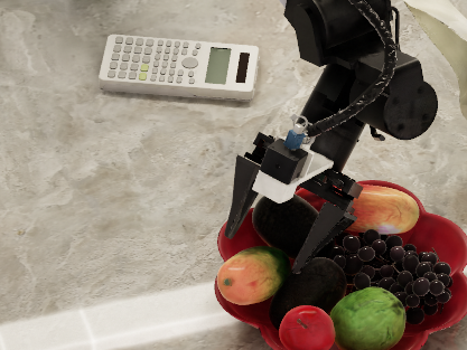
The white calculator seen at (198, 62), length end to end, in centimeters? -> 17cm.
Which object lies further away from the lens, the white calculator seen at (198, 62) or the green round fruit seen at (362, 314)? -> The white calculator.
